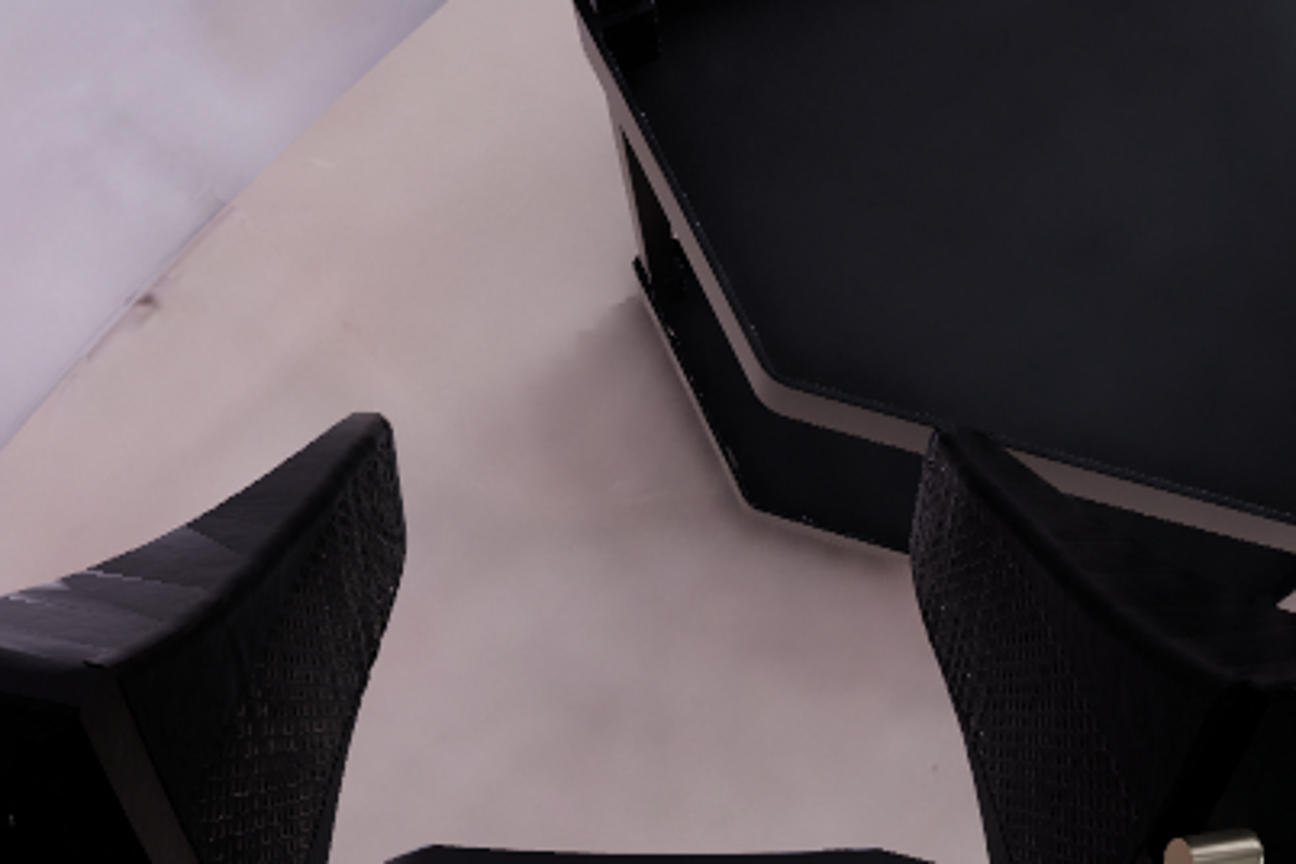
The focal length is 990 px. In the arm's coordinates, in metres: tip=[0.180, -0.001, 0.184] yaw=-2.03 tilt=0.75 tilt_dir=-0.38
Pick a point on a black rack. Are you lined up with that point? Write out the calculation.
Black rack: at (1246, 288)
Going straight down, the gripper lands at: (701, 589)
Gap right in the image: about 0.121 m
Gap up in the image: about 0.049 m
Image right, in the arm's axes = (cos(yaw), sin(yaw)) = (cos(-2.03), sin(-2.03)) = (-0.443, -0.896)
Image up, in the arm's axes = (-sin(yaw), cos(yaw)) = (0.896, -0.443)
Move = gap right * image right + gap up * image up = 0.121 * (-0.443, -0.896) + 0.049 * (0.896, -0.443) = (-0.010, -0.130) m
New position = tip + move = (0.180, -0.001) + (-0.010, -0.130) = (0.170, -0.131) m
Distance to move = sqrt((-0.010)^2 + (-0.130)^2) = 0.130 m
Lined up (within 0.02 m)? 0.130 >= 0.02, so no
